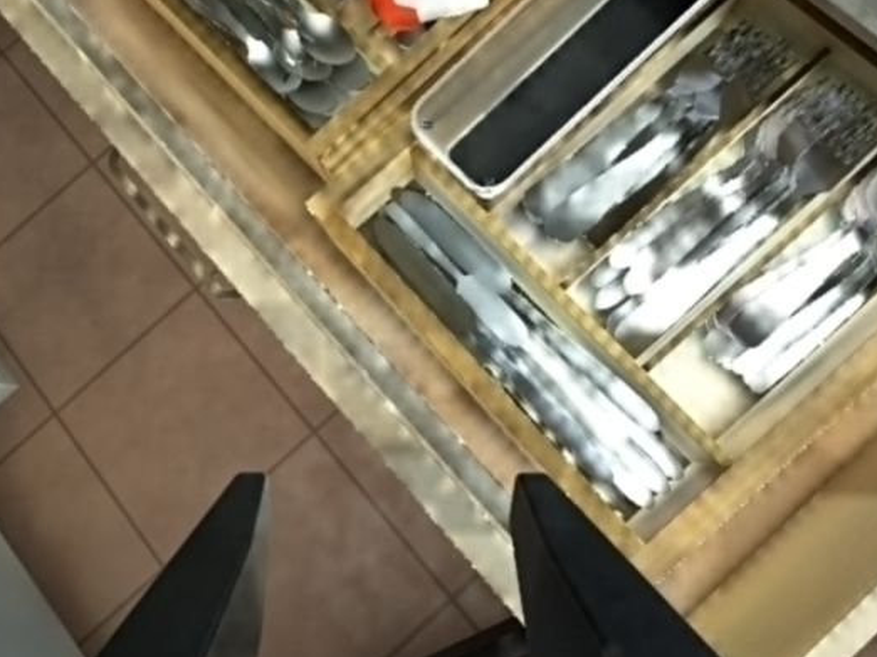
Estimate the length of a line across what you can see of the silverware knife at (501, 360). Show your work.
True span ≈ 21.9 cm
Opposite edges: (374, 221), (612, 481)
Span in pixels = √((612 - 374)² + (481 - 221)²) = 352 px
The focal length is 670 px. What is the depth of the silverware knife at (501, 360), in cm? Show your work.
Depth = focal length × true span / span in pixels = 670 × 21.9 / 352 = 41.7 cm
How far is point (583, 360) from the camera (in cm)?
41.4
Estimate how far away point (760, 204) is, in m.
0.422
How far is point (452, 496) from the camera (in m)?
0.294
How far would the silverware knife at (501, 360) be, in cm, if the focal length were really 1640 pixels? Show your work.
Depth = focal length × true span / span in pixels = 1640 × 21.9 / 352 = 102.0 cm
